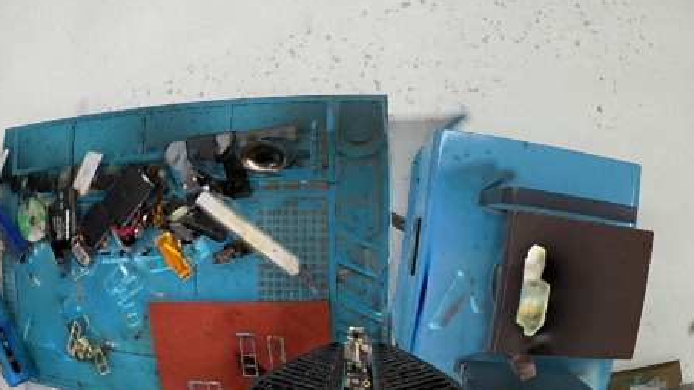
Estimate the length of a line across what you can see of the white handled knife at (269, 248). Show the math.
Actual size ≈ 12.9 cm
Edge pixels: (199, 195), (316, 284)
Size in pixels = √((316 − 199)² + (284 − 195)²) = 147 px
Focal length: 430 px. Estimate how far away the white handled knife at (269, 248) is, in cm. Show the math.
Distance from the camera = focal length × actual size ÷ size in pixels = 430 × 12.9 ÷ 147 = 37.7 cm
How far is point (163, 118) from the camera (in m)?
0.366
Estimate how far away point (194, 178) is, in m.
0.364
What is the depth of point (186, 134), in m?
0.367
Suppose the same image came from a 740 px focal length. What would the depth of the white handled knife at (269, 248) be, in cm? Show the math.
Distance from the camera = focal length × actual size ÷ size in pixels = 740 × 12.9 ÷ 147 = 64.9 cm
